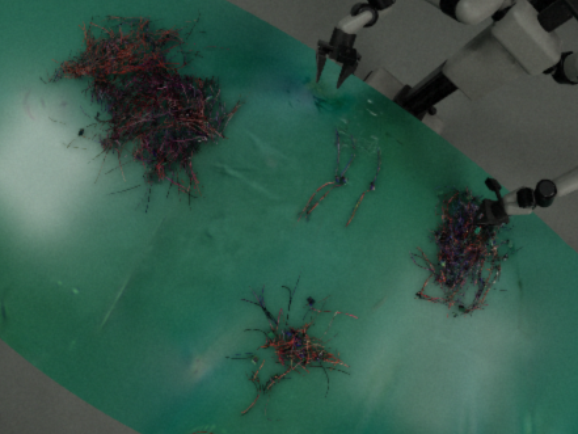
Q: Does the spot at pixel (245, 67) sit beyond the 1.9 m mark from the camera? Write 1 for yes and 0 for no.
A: 0
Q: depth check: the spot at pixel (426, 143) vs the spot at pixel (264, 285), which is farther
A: The spot at pixel (426, 143) is more distant.
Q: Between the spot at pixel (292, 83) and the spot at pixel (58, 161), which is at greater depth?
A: The spot at pixel (292, 83).
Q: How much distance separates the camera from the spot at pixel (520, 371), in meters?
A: 1.062 m, roughly.
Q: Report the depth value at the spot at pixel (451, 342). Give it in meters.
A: I'd estimate 1.003 m.
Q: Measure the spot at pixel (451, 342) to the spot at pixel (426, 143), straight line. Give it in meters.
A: It comes to 0.648 m.
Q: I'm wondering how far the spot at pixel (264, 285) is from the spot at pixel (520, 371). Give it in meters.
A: Around 1.047 m.
